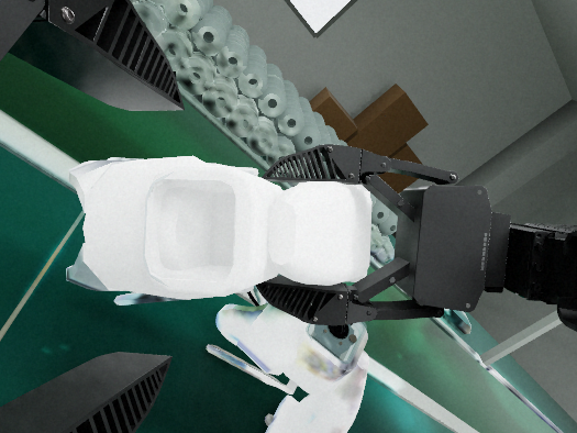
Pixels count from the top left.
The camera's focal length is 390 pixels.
### Point 6,215 and point 190,129: distance (cm)?
Roughly 43 cm.

### Which object, point 121,391 or point 408,189, has more distance to the camera?
Point 408,189.

### depth of point 255,156
Use cm.
Roughly 92 cm.

### How far back from the lens is point 3,141 (cm)?
Roughly 41 cm.

